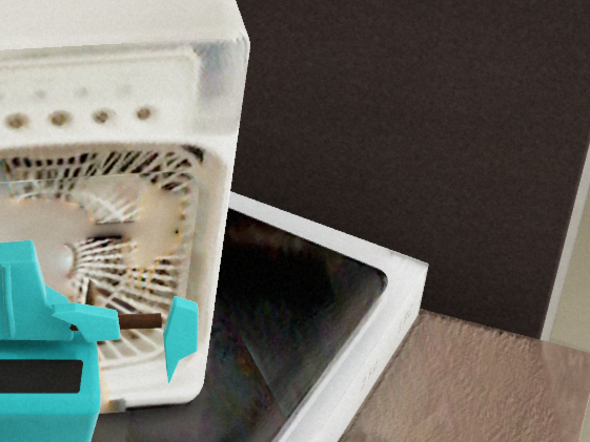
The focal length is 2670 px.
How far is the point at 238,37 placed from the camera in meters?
1.355

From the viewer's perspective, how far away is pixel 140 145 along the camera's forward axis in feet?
4.538

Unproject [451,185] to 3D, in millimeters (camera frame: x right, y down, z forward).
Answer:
(102, -23, 1731)

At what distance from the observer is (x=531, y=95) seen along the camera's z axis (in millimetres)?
1672

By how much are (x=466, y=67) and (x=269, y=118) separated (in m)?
0.141

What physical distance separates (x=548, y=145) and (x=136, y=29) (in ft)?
1.412

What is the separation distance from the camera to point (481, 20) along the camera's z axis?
164.7 cm

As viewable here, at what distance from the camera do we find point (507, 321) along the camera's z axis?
1790 millimetres

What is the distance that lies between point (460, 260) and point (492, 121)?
11.9 centimetres

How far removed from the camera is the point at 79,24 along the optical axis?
1336mm

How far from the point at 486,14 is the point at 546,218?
0.521 feet

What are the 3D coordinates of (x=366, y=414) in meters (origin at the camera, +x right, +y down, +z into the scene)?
(0.044, 0.118, 1.630)

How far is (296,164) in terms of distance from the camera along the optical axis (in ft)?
5.748

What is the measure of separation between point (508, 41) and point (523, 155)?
87 mm

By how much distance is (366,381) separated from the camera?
1624 millimetres

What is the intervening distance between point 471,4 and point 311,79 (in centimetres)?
12.4

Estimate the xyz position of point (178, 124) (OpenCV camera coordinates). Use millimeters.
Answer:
(-60, -50, 1380)

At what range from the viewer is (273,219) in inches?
66.56
